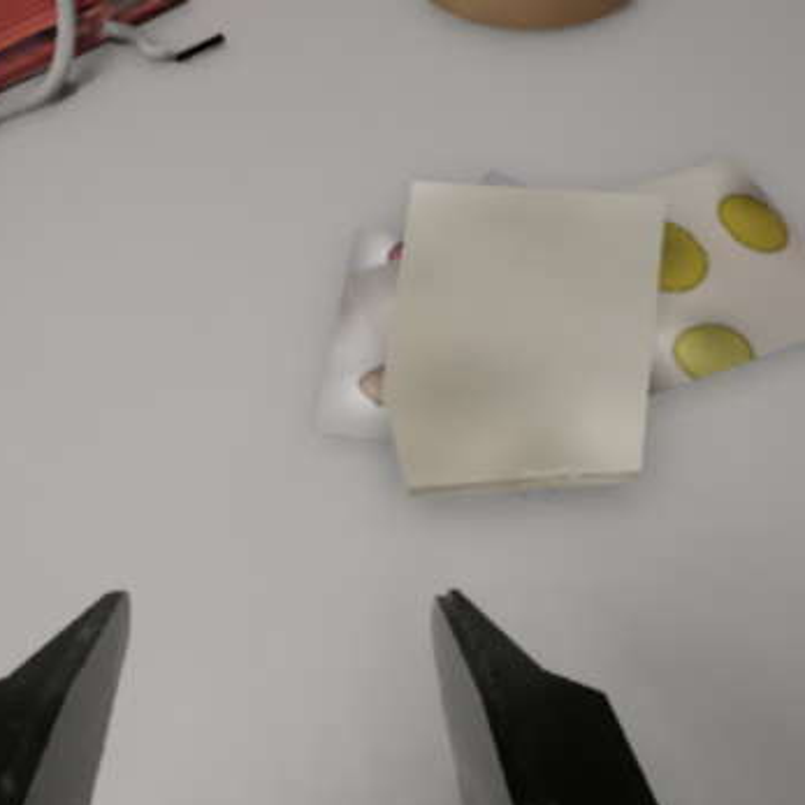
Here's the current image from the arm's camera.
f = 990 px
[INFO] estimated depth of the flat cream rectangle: 28 cm.
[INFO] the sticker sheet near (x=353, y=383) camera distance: 28 cm.
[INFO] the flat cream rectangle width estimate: 7 cm.
